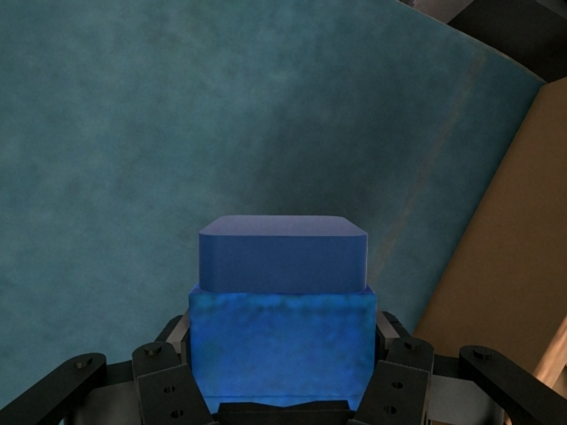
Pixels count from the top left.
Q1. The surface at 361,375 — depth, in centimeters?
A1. 11.9 cm

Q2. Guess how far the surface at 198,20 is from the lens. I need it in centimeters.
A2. 24.0 cm

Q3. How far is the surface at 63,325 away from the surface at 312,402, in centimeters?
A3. 26.0 cm

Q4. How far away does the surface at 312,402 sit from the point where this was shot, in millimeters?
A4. 83 mm

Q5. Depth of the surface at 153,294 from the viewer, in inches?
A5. 10.4 in

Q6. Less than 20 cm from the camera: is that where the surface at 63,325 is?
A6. No

